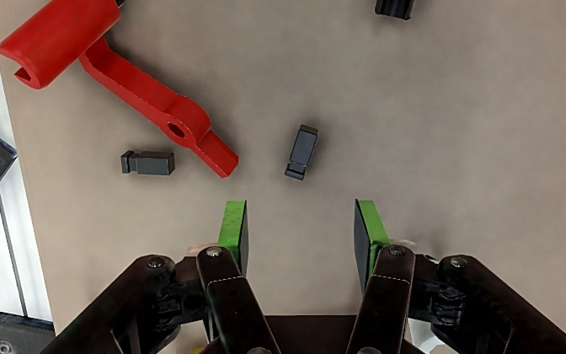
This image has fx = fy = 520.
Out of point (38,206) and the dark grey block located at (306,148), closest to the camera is the dark grey block located at (306,148).
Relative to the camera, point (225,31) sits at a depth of 27.3 centimetres.
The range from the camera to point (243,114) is 28.7 centimetres.
